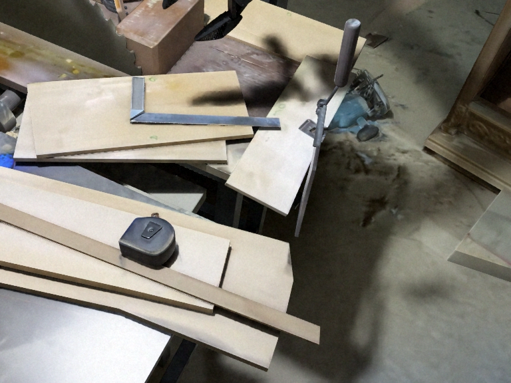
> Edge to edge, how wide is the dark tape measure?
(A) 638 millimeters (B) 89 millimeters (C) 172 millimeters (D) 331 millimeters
(B)
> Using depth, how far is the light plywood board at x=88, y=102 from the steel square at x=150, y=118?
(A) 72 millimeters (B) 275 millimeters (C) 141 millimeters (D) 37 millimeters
(C)
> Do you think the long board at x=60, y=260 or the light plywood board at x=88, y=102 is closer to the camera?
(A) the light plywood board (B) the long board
(B)
